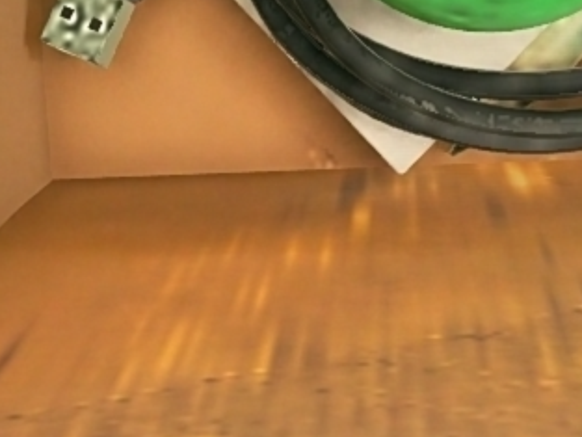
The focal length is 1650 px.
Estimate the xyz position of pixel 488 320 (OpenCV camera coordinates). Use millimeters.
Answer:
(25, 13, 209)

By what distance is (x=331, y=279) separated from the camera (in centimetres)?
22.9

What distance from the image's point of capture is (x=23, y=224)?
273 millimetres

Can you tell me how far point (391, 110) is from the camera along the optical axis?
28.4cm

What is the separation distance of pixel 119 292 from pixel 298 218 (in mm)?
49

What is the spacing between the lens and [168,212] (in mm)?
276

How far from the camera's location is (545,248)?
24.3 centimetres

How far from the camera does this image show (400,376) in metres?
0.19

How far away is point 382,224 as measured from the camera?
26.2cm

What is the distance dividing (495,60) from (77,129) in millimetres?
79

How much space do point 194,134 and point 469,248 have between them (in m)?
0.08

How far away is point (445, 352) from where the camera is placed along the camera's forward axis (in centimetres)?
19.8

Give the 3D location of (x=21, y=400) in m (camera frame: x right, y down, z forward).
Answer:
(-0.030, 0.020, 0.185)

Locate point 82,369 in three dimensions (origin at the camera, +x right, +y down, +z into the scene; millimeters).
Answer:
(-24, 18, 195)

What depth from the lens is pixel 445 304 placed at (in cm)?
21.7

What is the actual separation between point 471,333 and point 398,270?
3.1 cm
